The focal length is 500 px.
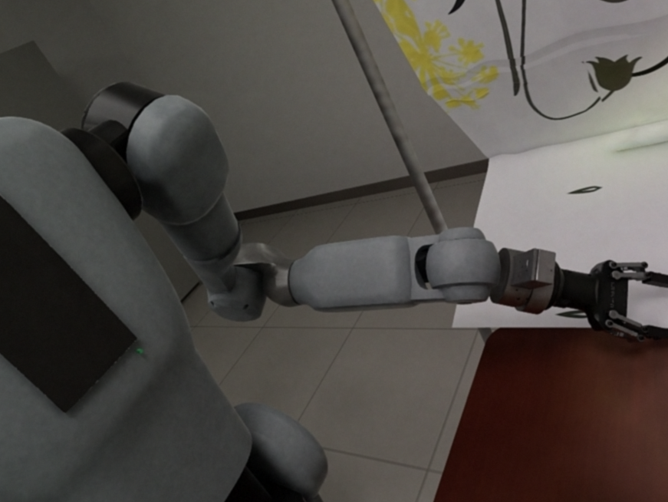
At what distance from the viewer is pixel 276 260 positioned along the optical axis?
0.77 m

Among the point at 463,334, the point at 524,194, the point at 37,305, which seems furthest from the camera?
the point at 463,334

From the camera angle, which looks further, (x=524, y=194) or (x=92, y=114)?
(x=524, y=194)

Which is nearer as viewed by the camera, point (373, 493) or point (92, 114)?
point (92, 114)

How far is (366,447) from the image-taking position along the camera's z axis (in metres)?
1.72

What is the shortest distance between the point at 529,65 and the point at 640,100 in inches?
8.79

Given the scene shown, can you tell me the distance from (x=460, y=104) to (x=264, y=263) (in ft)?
1.50

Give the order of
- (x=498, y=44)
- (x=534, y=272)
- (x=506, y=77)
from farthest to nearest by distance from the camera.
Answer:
(x=506, y=77), (x=498, y=44), (x=534, y=272)

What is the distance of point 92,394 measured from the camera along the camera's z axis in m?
0.35

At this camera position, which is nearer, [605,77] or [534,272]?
[534,272]

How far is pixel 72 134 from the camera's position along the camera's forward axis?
0.43 meters

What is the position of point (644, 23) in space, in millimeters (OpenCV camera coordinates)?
(402, -295, 651)

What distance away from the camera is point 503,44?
0.74 m

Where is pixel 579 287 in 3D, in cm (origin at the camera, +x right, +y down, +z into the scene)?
(31.2, 4.6, 64.5)

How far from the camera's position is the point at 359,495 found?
5.200ft

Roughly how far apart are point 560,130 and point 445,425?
42.16 inches

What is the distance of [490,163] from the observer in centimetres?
107.4

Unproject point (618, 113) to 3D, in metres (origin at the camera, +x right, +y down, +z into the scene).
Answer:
(0.492, -0.238, 0.872)

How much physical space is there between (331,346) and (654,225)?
1.65m

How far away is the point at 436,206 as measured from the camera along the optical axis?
83.3 cm

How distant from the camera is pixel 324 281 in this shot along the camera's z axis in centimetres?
71.2

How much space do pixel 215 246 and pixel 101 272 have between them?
0.27 m

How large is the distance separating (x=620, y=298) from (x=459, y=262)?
8.72 inches
